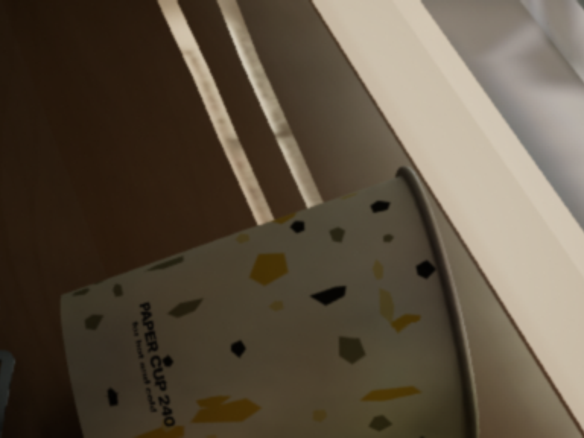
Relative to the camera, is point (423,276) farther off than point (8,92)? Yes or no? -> no
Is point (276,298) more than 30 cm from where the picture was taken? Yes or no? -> yes
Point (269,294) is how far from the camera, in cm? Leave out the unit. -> 42.8
